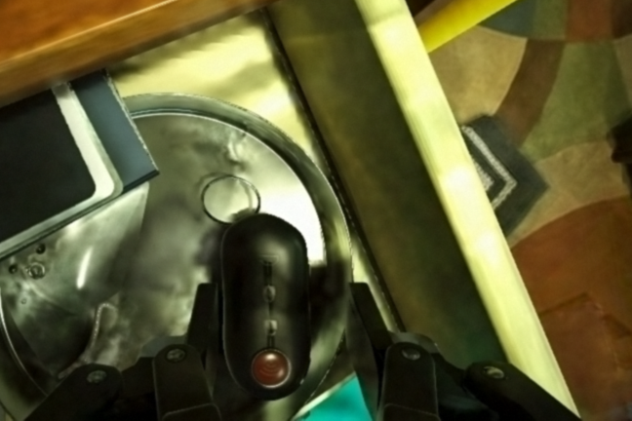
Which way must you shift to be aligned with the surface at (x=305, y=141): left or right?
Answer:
right
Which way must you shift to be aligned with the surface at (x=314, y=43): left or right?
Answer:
right
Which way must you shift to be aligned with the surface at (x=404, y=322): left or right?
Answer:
right
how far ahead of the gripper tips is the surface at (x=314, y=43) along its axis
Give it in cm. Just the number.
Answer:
2.2
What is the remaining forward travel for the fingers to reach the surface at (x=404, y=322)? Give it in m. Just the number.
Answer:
0.019
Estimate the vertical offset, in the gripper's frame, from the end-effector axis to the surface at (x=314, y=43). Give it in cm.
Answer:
up: 8.7
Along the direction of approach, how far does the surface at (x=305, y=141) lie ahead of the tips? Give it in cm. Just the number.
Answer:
4.5
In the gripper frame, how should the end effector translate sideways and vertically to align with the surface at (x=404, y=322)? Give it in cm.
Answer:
right: 5.1, down: 2.1
